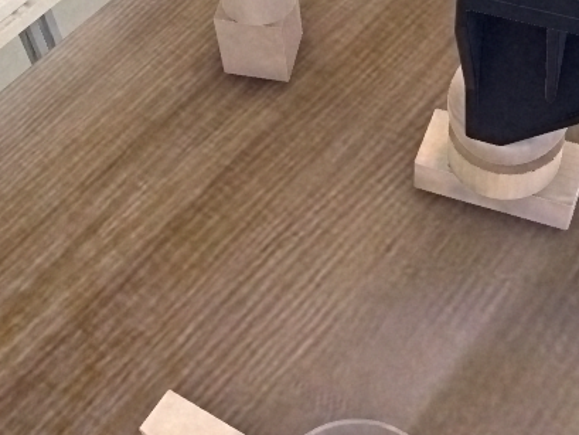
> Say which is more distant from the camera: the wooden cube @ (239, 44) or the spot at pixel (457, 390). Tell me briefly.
The wooden cube @ (239, 44) sits farther back.
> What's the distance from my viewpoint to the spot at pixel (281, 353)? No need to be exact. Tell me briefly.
Maybe 35 cm.
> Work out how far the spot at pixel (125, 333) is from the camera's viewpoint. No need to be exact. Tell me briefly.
Roughly 36 cm.
